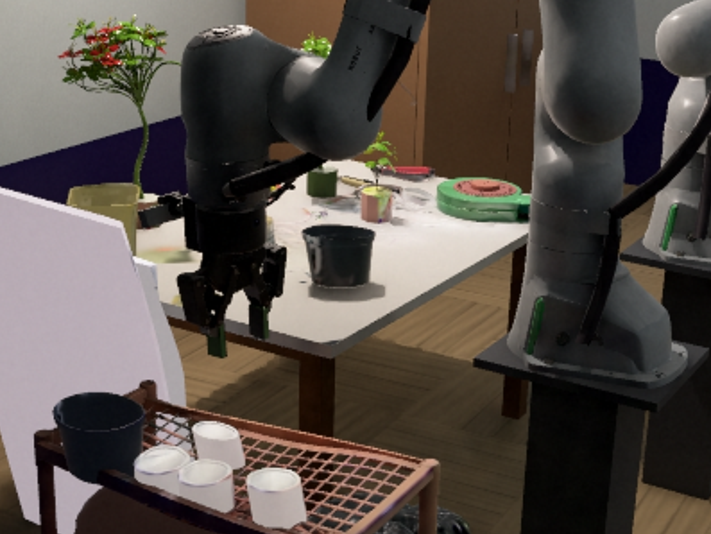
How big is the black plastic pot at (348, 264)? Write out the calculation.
Physical size: about 8.8 cm
Opposite edges: (308, 256), (372, 256)
Size in pixels = 372 - 308 = 64 px
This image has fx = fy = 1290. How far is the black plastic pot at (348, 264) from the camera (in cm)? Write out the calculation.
Depth = focal length * physical size / size in pixels = 1290 * 8.8 / 64 = 177.4 cm
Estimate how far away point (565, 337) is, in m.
1.54
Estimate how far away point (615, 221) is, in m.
1.51
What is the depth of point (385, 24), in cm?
129.4
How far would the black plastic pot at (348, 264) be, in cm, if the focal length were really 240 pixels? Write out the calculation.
Depth = focal length * physical size / size in pixels = 240 * 8.8 / 64 = 33.0 cm
